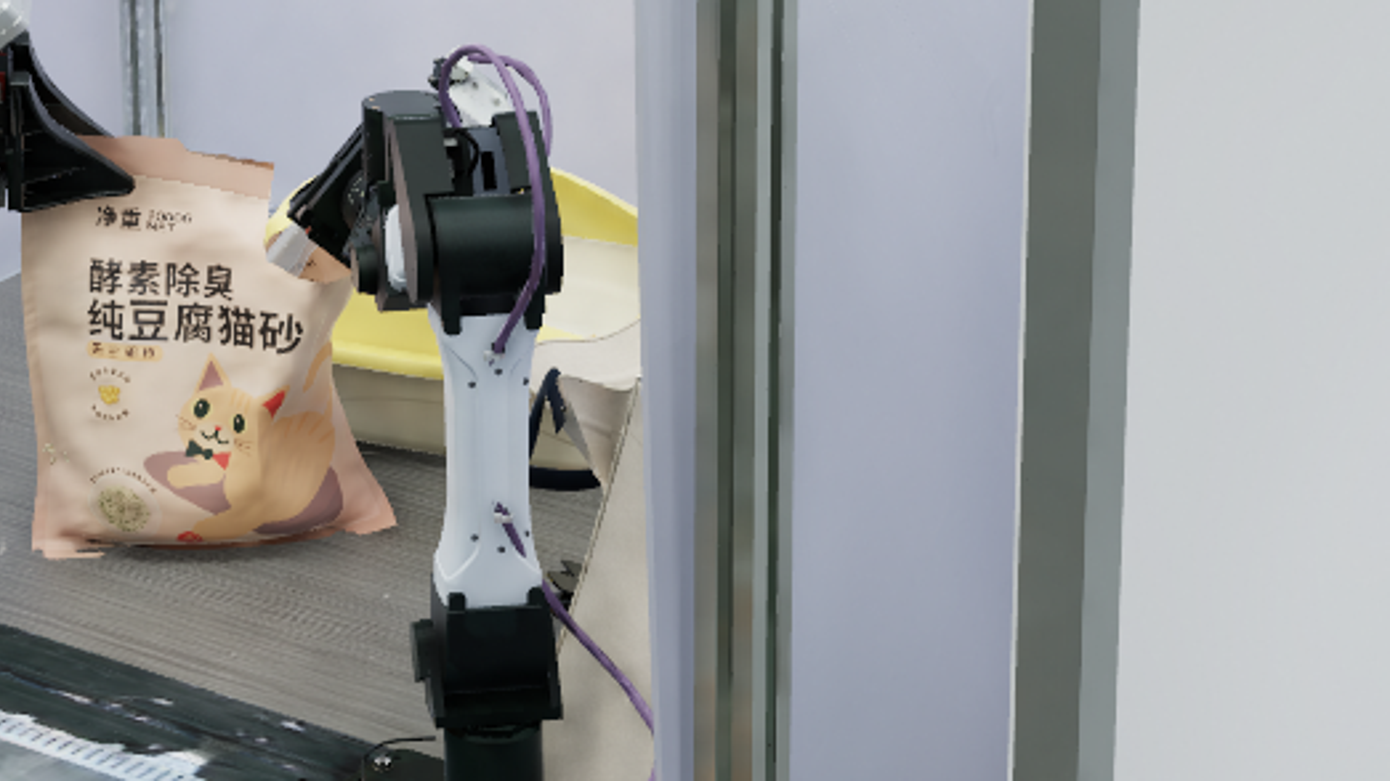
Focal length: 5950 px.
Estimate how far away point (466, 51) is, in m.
3.63
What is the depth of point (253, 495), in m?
4.11
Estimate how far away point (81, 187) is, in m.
4.07
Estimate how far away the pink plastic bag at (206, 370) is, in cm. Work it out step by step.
Actual span ~ 27.8 cm
Endpoints: (197, 151), (214, 549)
Span in pixels = sqrt((214 - 197)**2 + (549 - 151)**2) = 398 px
Depth = focal length * actual span / span in pixels = 5950 * 27.8 / 398 = 415.6 cm
